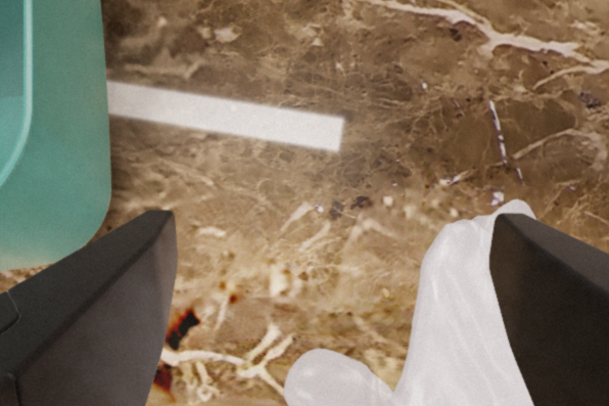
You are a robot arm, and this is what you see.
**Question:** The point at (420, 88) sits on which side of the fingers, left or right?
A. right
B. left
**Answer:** A

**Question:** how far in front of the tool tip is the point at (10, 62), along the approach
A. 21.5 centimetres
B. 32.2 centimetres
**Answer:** B

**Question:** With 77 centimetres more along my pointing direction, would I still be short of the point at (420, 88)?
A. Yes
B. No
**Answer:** B

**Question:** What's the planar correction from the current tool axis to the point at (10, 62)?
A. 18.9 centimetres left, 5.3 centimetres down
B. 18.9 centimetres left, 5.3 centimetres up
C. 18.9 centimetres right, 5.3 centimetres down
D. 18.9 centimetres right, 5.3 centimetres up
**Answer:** A

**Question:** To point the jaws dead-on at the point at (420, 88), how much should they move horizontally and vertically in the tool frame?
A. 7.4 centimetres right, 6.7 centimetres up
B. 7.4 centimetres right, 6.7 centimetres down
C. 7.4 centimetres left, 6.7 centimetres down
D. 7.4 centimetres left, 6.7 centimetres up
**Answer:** B

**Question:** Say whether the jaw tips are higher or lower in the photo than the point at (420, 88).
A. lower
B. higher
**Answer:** A

